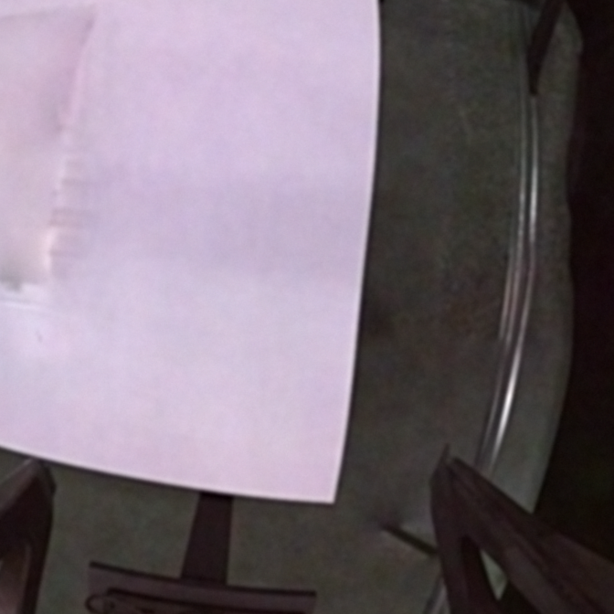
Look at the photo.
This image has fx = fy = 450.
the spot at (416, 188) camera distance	103.1 cm
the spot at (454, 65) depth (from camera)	103.3 cm
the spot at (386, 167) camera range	101.9 cm
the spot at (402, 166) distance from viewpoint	102.4 cm
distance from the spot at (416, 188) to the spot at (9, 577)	107.1 cm
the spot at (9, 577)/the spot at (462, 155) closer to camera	the spot at (9, 577)
